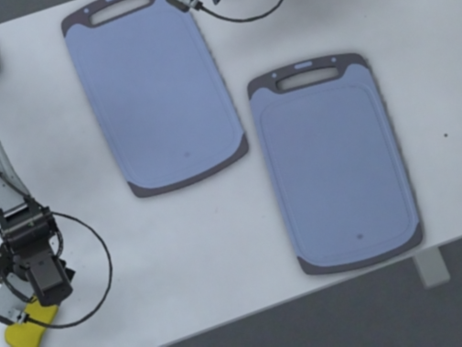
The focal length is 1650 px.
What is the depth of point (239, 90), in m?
3.070
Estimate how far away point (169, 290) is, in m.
2.911
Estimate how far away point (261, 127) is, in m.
3.027
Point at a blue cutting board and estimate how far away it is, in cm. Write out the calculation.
Pixel: (304, 137)
Edges: (299, 61), (367, 265)
Size in the image = sqrt((367 - 299)^2 + (265 - 61)^2) = 215 px
Physical size ≈ 40.1 cm
Depth = focal length * physical size / size in the image = 1650 * 40.1 / 215 = 307.7 cm
